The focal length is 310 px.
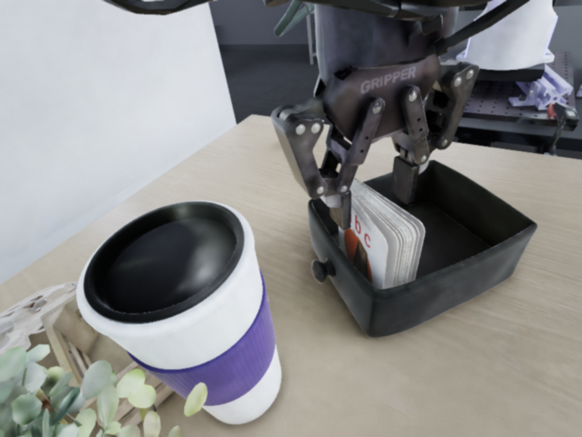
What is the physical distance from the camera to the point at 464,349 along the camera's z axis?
25.7cm

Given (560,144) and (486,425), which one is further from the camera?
(560,144)

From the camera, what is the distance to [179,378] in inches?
6.23

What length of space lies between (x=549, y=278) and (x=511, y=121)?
0.471 m

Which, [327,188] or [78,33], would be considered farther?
[78,33]

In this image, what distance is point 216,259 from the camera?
15.9cm

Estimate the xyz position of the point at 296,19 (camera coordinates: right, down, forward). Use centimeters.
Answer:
(1.3, -45.2, 69.6)

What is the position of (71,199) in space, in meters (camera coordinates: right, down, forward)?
(-0.367, -0.031, 0.512)

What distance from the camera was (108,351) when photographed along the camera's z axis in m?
0.293

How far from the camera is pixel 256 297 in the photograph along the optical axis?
0.549 feet

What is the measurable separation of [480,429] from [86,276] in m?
0.271

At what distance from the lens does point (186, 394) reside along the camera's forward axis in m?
0.178

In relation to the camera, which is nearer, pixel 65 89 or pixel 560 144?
pixel 65 89

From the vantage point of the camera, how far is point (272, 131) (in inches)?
24.42

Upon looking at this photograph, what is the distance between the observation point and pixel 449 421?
0.222m

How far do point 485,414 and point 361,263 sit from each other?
0.457 feet

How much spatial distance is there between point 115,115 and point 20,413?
53.5 centimetres
